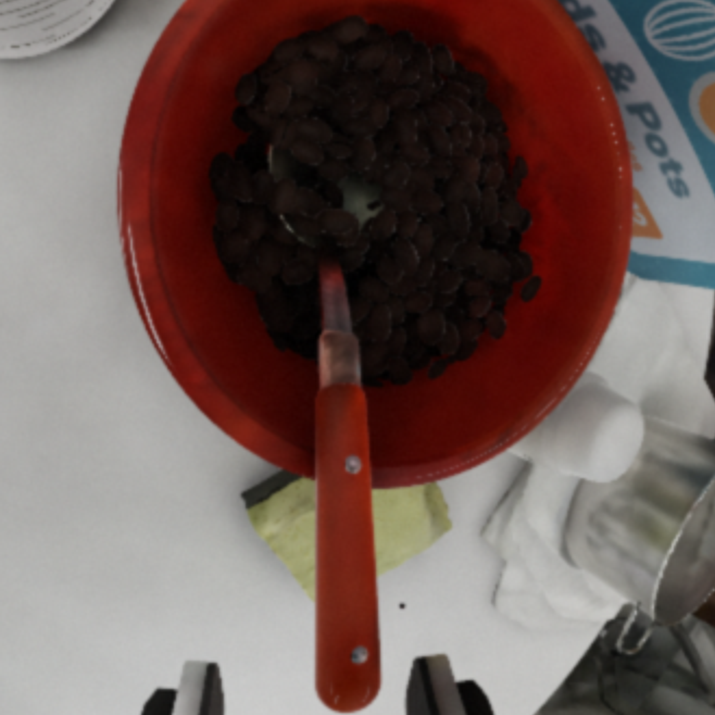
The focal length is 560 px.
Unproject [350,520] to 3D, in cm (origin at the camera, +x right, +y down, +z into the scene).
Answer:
(-0.1, 4.0, 13.3)

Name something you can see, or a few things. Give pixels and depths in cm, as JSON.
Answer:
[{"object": "red spoon", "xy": [346, 468], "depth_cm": 13.6}, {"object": "red bowl", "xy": [177, 111], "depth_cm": 11.9}]

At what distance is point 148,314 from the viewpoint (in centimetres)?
11.8

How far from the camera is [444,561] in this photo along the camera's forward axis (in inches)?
9.97

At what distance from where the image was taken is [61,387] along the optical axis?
0.541ft

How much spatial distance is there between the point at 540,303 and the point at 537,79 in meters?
0.08

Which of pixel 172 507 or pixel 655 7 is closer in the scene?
pixel 655 7

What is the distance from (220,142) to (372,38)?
0.06 meters

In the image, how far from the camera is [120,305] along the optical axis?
167mm

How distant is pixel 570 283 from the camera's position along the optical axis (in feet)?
0.61

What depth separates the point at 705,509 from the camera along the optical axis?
27.0cm

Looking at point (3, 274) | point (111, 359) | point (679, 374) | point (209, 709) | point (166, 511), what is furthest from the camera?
point (679, 374)

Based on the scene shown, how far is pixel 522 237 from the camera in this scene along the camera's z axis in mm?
198

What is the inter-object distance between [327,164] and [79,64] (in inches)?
3.41

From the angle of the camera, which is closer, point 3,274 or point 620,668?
point 3,274

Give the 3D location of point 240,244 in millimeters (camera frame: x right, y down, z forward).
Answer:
(-35, -33, 160)

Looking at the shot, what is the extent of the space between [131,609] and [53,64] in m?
0.20

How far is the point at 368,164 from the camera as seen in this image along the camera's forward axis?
163 millimetres
